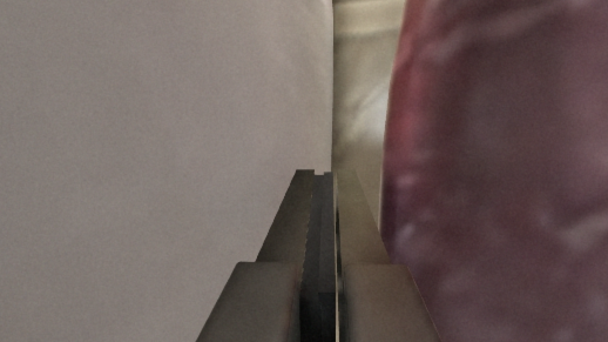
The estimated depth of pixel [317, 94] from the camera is 11 cm.
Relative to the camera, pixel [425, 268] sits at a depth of 7 cm.
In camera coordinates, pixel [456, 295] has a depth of 7 cm.
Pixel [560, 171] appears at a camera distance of 6 cm.
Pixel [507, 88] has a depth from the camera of 6 cm.
